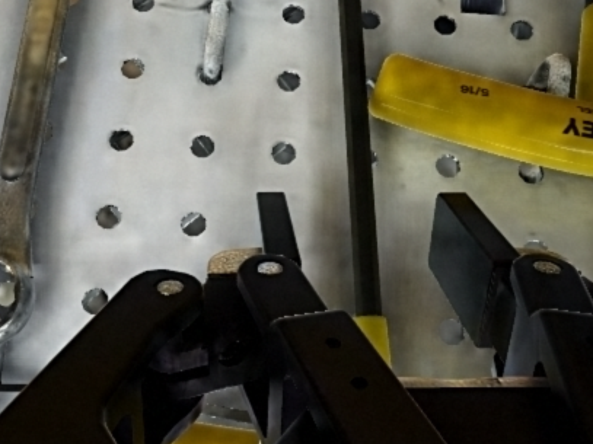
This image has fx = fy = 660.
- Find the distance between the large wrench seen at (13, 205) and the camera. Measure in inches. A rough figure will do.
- ~7 in
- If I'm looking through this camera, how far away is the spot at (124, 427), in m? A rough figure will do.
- ~0.10 m
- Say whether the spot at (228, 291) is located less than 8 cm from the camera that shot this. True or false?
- False
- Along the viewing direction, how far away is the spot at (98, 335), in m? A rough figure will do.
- ~0.10 m
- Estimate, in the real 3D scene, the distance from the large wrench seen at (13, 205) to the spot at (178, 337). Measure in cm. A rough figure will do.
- ~9 cm
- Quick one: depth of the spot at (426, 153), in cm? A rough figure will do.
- ~21 cm
